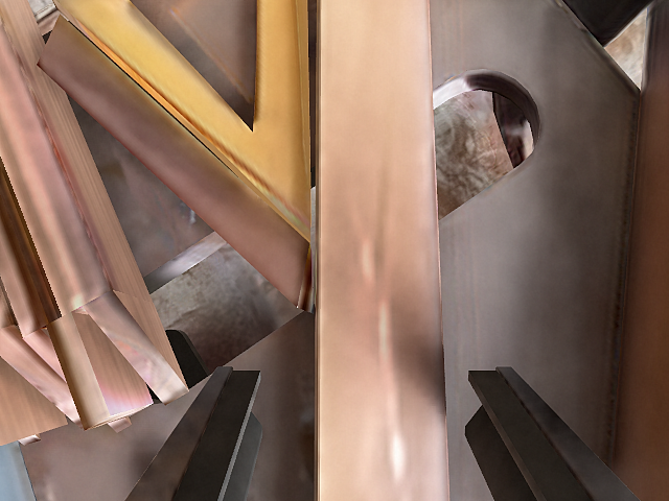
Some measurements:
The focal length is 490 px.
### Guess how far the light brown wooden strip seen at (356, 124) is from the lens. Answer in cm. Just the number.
15.1

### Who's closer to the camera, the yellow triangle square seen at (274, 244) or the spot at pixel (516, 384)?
spot at pixel (516, 384)

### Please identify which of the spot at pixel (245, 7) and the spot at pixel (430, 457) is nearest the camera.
spot at pixel (430, 457)

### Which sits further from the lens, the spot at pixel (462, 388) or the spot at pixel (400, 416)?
spot at pixel (462, 388)

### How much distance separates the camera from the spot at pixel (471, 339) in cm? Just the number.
16.9

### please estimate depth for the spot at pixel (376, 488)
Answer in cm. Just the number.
13.2

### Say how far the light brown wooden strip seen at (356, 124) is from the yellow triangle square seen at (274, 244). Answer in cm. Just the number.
4.5

